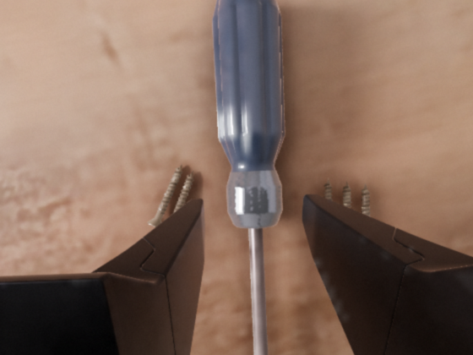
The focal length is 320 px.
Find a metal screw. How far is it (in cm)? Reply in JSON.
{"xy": [165, 199], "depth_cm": 14.0}
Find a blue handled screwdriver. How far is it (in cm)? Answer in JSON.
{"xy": [262, 122], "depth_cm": 11.8}
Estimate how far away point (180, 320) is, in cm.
7.0
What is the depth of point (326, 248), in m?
0.089
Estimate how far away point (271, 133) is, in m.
0.120
